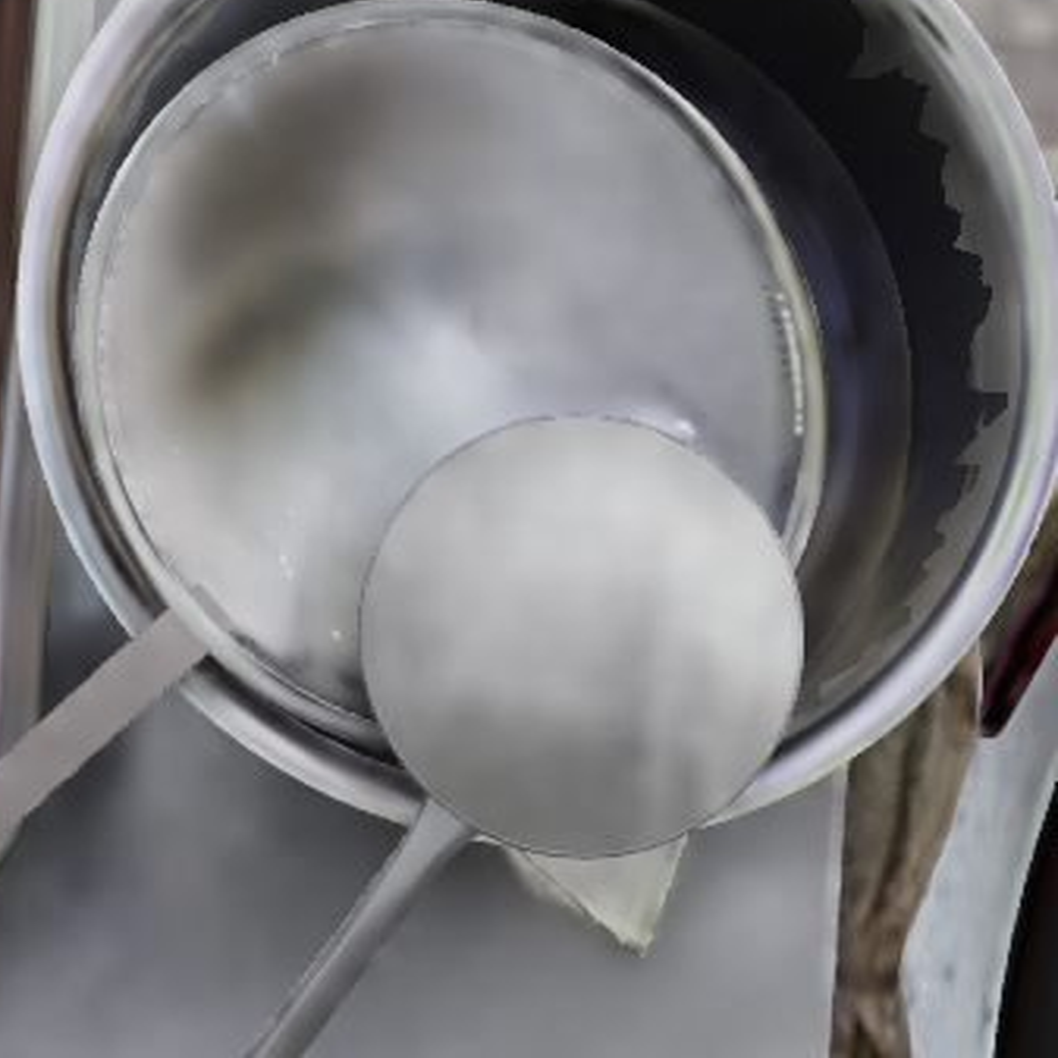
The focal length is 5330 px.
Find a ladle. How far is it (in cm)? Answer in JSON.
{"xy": [522, 642], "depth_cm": 101.9}
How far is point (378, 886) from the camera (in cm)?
102.4
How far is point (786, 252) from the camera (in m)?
1.081
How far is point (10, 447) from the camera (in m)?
1.089
